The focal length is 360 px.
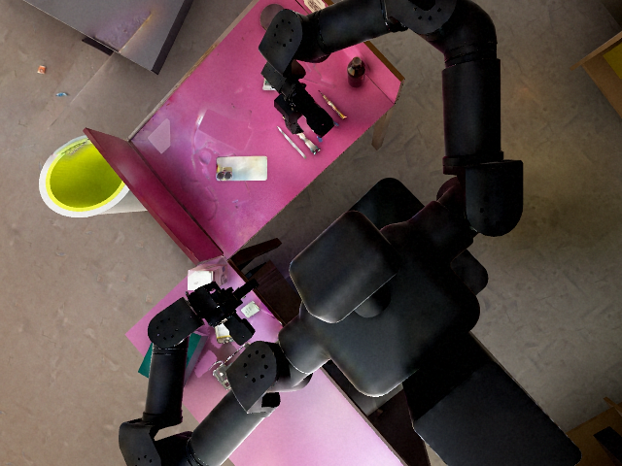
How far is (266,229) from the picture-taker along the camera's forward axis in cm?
188.8

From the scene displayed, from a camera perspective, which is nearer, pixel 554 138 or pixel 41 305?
pixel 554 138

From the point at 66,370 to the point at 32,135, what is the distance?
1.452 meters

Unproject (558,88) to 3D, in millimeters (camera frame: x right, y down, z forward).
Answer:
(1147, -669, 1655)

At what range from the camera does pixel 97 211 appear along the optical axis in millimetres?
1473

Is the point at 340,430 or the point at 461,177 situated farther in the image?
the point at 340,430

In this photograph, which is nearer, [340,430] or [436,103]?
[340,430]

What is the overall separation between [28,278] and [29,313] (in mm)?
221

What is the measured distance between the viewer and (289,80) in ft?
2.383

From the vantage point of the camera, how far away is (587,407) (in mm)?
1725

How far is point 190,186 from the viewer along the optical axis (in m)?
1.148

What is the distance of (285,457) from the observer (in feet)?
3.811

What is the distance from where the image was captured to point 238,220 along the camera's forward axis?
3.717 ft

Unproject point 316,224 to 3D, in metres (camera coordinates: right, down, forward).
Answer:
(0.028, -0.043, 1.851)

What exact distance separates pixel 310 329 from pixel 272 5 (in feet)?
3.182

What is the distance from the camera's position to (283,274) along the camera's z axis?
1.891 m

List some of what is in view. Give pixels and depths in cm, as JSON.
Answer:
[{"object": "black bottle", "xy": [357, 80], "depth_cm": 99.4}, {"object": "phone back cover", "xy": [231, 163], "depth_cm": 112.2}]

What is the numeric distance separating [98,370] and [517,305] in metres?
2.400
